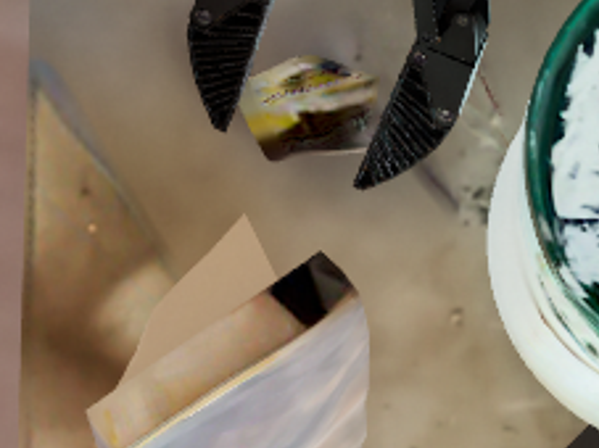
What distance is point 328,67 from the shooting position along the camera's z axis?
1722 mm

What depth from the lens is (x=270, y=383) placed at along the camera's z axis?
161.2 centimetres

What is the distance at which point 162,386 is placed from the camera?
1.591 meters

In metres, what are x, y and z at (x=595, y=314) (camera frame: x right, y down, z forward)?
(0.107, 0.033, 1.628)

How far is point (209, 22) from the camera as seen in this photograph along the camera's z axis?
1.683 m

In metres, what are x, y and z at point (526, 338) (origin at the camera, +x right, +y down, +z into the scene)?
(0.091, 0.046, 1.808)

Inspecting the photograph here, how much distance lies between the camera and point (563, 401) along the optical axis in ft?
6.056

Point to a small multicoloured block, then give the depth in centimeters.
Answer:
(278, 119), 171.9 centimeters

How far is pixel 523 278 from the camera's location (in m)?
1.739

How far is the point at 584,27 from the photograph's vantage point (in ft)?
5.391

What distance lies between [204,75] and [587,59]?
14.9cm

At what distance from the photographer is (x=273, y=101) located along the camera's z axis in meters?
1.720
